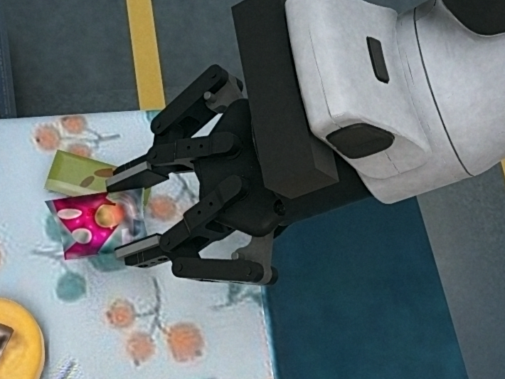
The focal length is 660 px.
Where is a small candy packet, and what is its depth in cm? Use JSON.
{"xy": [81, 216], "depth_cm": 42.3}
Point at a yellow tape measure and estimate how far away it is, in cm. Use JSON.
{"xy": [3, 352], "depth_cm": 43.3}
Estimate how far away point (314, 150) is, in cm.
28.1
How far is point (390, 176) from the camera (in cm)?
31.6
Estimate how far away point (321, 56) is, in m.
0.269
